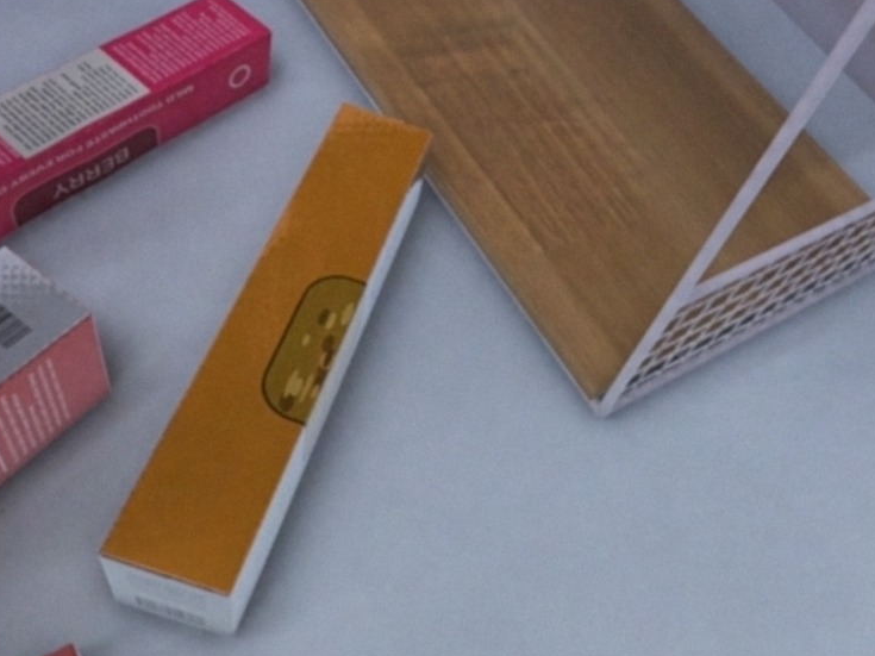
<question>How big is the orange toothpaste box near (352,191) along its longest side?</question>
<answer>about 19.3 cm</answer>
